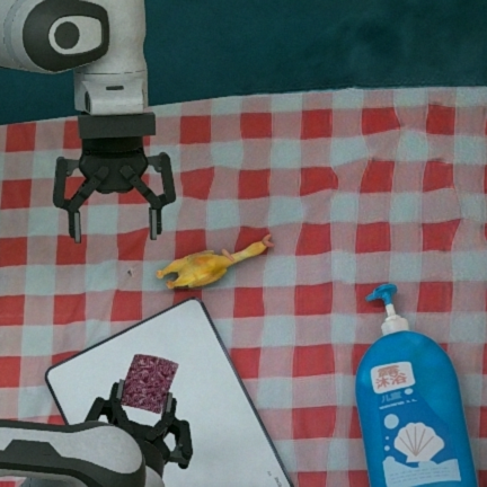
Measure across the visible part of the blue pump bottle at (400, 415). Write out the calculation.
Physical span ~ 12.9 cm
Edges: (359, 422), (463, 405)
Span in pixels = sqrt((463 - 359)**2 + (422 - 405)**2) = 105 px
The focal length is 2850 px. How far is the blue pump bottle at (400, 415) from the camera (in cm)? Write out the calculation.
Distance from the camera = focal length * physical span / span in pixels = 2850 * 12.9 / 105 = 350.1 cm
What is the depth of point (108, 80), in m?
3.382
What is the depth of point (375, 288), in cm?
364.8
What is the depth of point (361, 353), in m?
3.621
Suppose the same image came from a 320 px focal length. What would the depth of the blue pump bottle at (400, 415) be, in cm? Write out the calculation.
Distance from the camera = focal length * physical span / span in pixels = 320 * 12.9 / 105 = 39.3 cm
